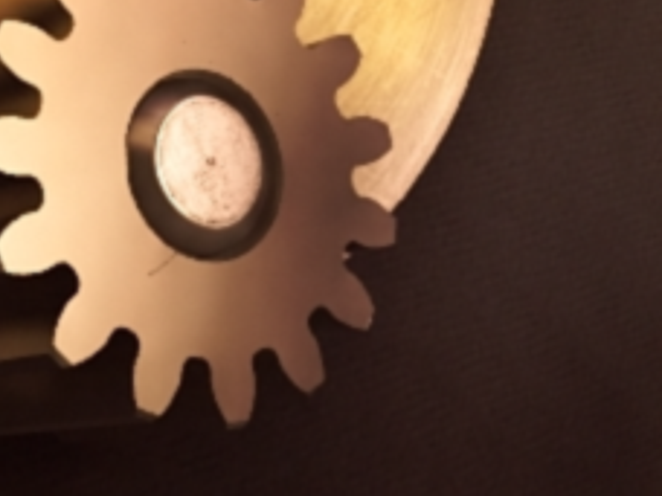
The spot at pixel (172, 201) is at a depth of 13.5 centimeters.
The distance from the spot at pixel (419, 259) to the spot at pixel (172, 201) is 6.8 centimeters.
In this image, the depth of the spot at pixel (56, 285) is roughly 13.1 centimeters.
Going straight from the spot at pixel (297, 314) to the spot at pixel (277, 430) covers 4.2 centimeters.
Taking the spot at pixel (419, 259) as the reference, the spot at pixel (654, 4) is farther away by 3.6 centimeters.
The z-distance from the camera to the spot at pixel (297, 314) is 14.2 centimeters.
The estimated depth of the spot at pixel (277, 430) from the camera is 18.1 centimeters.
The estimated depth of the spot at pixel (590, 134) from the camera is 22.1 centimeters.
